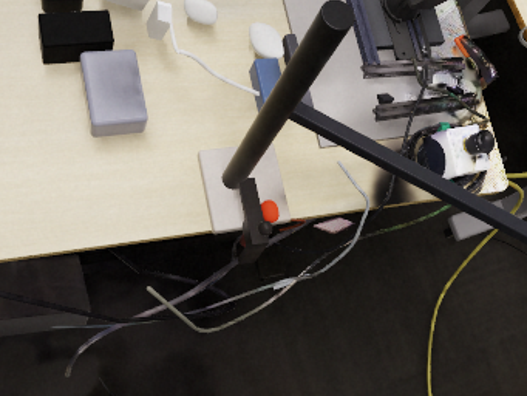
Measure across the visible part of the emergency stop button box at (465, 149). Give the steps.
True span: about 11.7 cm
Edge pixels: (426, 158), (494, 144)
Span in the image = sqrt((494 - 426)^2 + (158 - 144)^2) = 69 px
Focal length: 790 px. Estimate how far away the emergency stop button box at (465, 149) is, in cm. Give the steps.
Depth = focal length * true span / span in the image = 790 * 11.7 / 69 = 134.0 cm
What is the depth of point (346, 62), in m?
1.346
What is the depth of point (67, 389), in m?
1.794
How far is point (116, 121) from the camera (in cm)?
112.8
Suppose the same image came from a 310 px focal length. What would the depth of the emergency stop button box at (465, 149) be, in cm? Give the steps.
Depth = focal length * true span / span in the image = 310 * 11.7 / 69 = 52.6 cm
